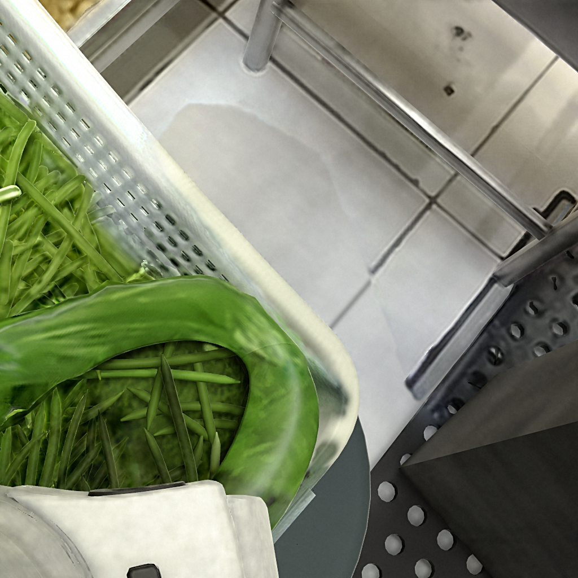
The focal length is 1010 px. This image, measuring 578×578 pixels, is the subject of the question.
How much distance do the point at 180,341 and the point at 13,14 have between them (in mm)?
175

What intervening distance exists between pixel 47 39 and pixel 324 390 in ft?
0.727

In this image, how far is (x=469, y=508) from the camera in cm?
87.6

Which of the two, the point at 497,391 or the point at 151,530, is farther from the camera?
the point at 497,391

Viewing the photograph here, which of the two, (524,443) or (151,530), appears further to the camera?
(524,443)

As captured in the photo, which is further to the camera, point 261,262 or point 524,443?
point 524,443

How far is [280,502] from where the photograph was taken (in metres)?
0.465

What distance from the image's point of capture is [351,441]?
617mm

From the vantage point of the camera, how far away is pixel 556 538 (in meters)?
0.763

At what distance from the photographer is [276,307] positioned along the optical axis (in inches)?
20.08

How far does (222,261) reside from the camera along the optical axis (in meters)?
0.507

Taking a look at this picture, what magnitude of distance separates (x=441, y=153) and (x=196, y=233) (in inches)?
19.21

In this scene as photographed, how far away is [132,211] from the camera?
0.523 metres

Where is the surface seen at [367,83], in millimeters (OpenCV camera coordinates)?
(73, -190, 933)

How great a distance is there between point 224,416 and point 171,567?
8.11 inches

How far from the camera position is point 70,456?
48.3 cm

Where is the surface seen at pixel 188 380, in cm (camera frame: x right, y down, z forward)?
(-4.9, 4.5, 49.5)
